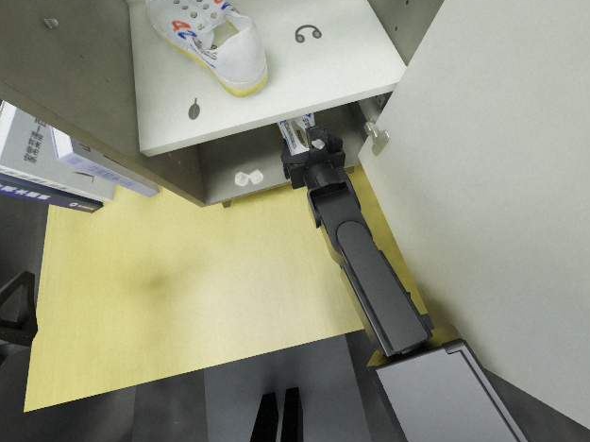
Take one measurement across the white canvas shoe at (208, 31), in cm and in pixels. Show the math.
Real span: about 8.6 cm
Edge pixels: (188, 56), (230, 4)
Span in the image = sqrt((230 - 188)^2 + (56 - 4)^2) = 67 px
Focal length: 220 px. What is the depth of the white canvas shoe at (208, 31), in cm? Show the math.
Depth = focal length * real span / span in the image = 220 * 8.6 / 67 = 28.2 cm
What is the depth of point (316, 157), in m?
0.355
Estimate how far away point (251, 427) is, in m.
0.830
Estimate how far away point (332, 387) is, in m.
0.853
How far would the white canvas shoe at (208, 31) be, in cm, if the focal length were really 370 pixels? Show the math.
Depth = focal length * real span / span in the image = 370 * 8.6 / 67 = 47.5 cm
